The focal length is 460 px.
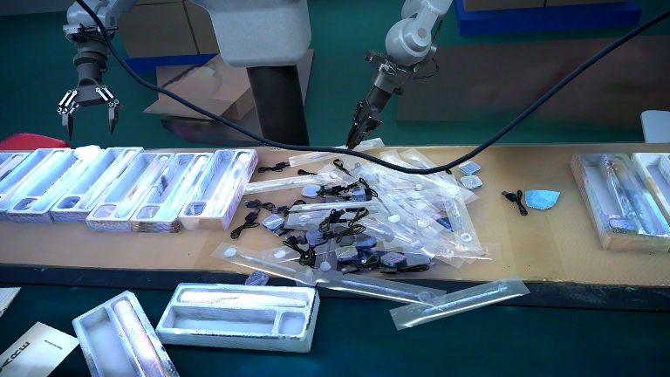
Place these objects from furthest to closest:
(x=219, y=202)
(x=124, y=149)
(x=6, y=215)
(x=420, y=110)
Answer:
(x=420, y=110) > (x=124, y=149) > (x=6, y=215) > (x=219, y=202)

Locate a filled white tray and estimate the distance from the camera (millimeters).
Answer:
(229, 172), 1114 millimeters

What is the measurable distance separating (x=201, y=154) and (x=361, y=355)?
68.2 centimetres

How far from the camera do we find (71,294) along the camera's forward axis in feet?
2.986

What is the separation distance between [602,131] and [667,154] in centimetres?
167.2

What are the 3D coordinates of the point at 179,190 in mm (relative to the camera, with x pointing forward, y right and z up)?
(1071, -359, -5)

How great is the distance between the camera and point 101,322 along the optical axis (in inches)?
33.24

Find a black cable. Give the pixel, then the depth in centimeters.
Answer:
(317, 149), 64.1 centimeters

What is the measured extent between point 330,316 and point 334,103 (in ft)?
7.789

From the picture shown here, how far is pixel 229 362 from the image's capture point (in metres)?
0.754

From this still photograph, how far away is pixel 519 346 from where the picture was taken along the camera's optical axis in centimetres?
72.1

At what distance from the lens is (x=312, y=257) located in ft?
2.910

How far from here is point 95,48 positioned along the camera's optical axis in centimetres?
106.2

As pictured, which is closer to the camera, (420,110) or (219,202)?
(219,202)

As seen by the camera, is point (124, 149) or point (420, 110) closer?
point (124, 149)

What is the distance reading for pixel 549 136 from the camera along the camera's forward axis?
8.165 feet

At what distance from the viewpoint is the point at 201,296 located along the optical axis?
2.719 ft

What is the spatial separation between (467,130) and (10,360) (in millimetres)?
2327

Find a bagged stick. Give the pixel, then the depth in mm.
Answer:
(364,203), 942 mm

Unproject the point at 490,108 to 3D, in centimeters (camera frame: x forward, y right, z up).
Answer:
(270.3, 90.7, 46.5)
